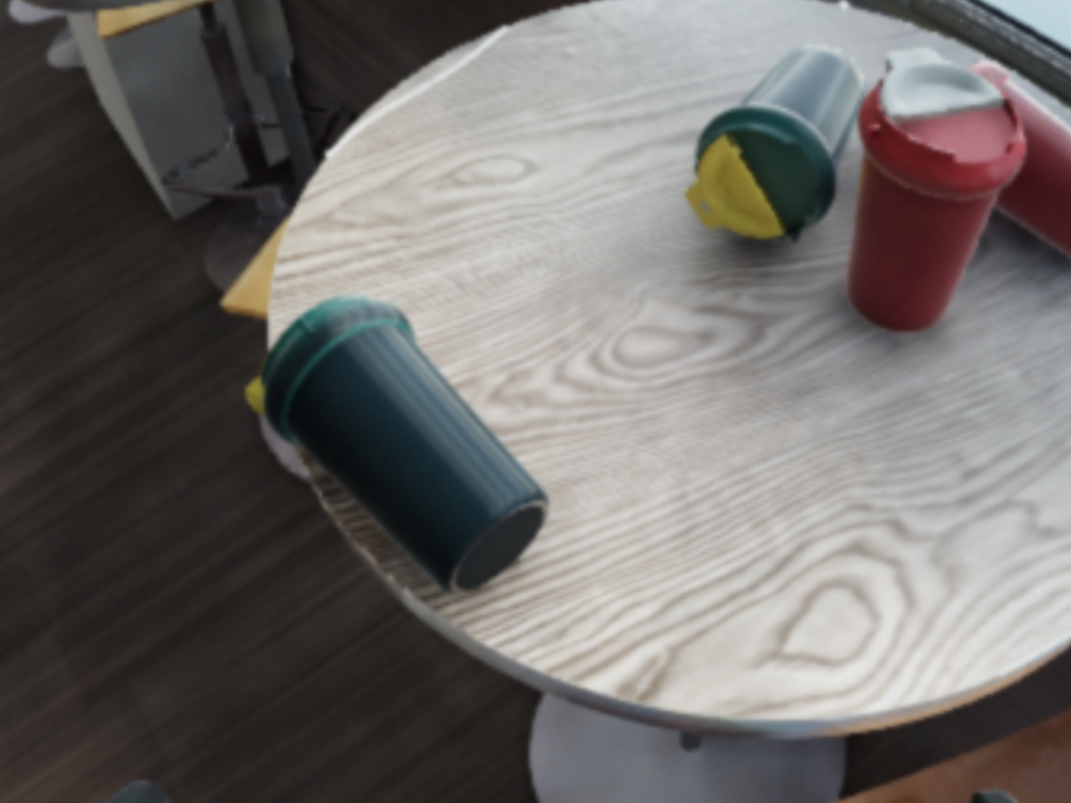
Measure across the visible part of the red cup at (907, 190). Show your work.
Real span ≈ 7.1 cm
Endpoints: (860, 166), (984, 229)
Span in pixels = √((984 - 860)² + (229 - 166)²) = 139 px
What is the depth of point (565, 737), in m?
1.418
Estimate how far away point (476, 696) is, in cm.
147.4
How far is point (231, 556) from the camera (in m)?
1.617
